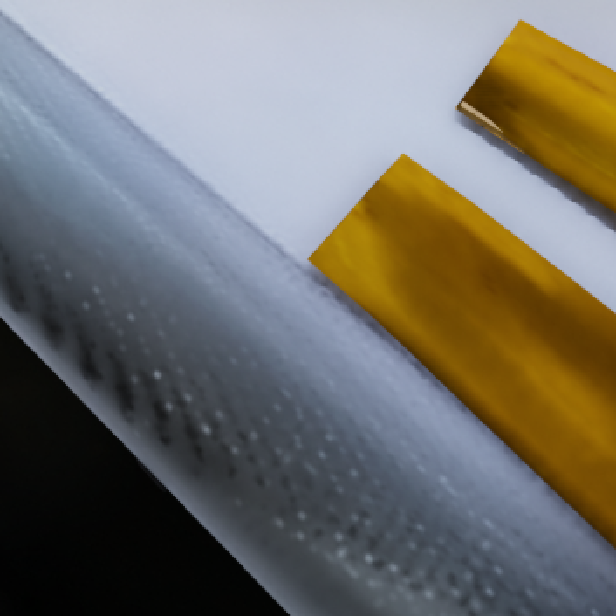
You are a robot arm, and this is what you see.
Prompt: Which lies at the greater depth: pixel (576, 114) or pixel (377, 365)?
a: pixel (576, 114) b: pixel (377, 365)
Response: a

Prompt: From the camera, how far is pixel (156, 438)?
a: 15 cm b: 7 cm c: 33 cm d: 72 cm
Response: a

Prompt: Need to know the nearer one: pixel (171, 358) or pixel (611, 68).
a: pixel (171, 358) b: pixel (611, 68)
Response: a

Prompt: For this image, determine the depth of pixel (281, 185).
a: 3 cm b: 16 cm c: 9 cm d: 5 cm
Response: b

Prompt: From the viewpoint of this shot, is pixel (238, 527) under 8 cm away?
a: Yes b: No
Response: b

